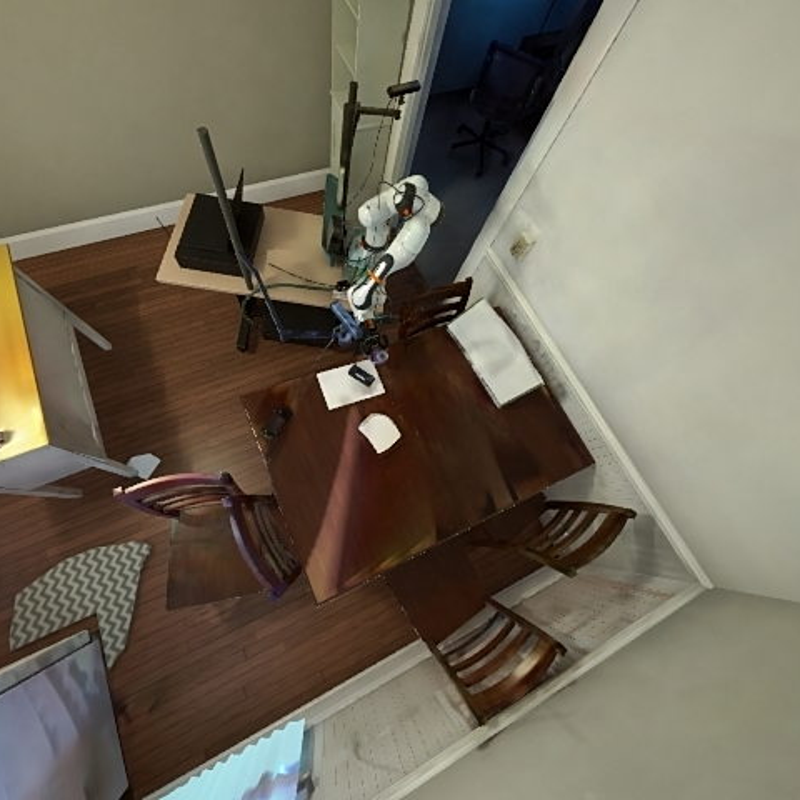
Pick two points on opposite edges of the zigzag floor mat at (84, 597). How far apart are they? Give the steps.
True span ≈ 59.6 cm
Endpoints: (27, 587), (133, 607)
Apparent span = √((133 − 27)² + (607 − 587)²) = 108 px
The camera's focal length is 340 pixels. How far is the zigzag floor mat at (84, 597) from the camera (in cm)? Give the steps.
Depth = focal length × true span ÷ apparent span = 340 × 59.6 ÷ 108 = 187.6 cm
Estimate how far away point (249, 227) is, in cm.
184.8
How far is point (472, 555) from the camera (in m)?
2.258
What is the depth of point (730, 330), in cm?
108.1
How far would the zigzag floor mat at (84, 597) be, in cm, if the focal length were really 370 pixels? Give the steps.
Depth = focal length × true span ÷ apparent span = 370 × 59.6 ÷ 108 = 204.2 cm
